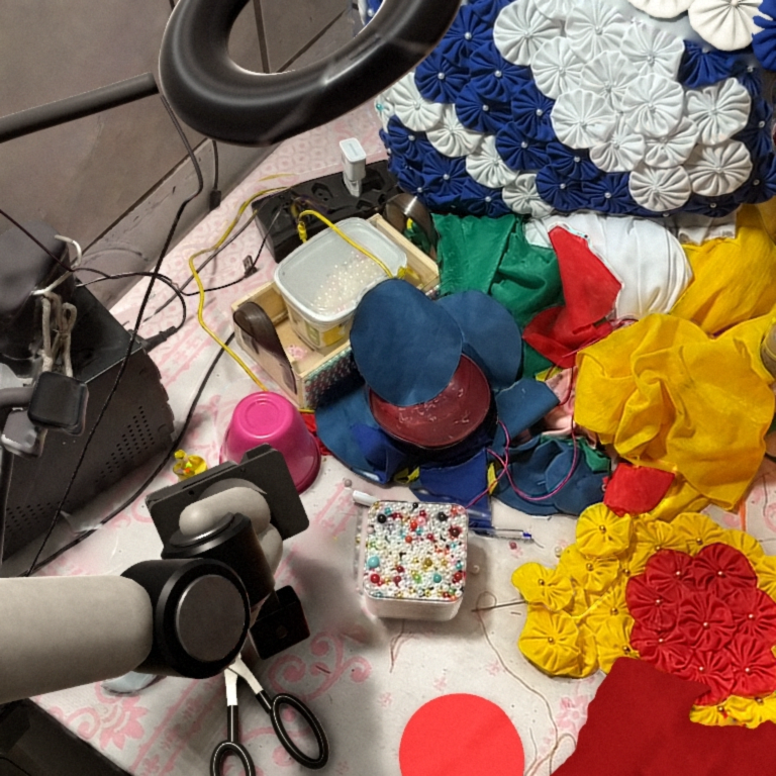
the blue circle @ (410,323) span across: 4.4 inches
